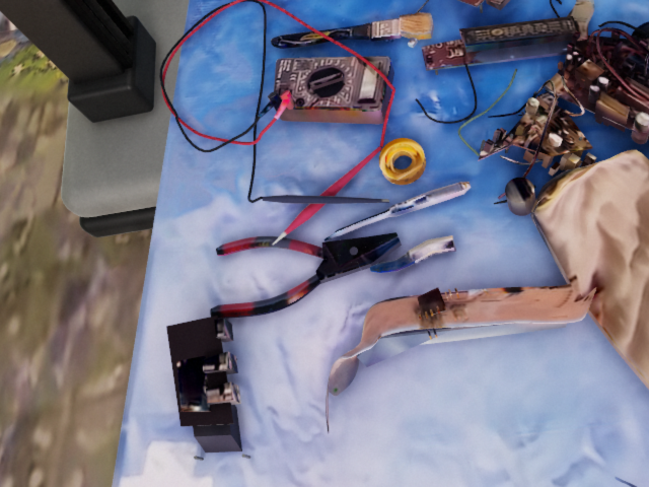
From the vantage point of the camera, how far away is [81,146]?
1.362 meters

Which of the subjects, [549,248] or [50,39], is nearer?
[549,248]

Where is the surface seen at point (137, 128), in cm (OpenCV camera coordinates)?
(-33.8, -20.8, 134.4)

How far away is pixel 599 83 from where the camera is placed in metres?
0.653

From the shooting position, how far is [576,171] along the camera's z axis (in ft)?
2.109

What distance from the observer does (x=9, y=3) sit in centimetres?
110.9

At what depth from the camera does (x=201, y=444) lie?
652 millimetres

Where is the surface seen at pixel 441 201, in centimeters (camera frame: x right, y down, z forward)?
(10.9, -3.9, 68.4)

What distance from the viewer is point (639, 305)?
0.579 m

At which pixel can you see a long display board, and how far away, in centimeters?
(479, 43), 71.5 centimeters

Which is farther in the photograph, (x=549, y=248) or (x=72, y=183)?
(x=72, y=183)

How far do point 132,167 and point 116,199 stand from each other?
0.064m

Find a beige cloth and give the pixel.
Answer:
(635, 246)

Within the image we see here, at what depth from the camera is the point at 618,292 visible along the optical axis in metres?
0.590

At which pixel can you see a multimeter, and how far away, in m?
(359, 83), 0.728 m

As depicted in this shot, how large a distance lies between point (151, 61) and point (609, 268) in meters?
1.010

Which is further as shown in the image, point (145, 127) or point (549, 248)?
point (145, 127)

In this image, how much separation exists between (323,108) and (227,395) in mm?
291

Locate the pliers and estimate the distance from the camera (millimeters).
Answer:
[365, 256], 678 millimeters

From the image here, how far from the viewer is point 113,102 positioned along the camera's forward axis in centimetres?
131.3

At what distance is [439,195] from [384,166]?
61 millimetres
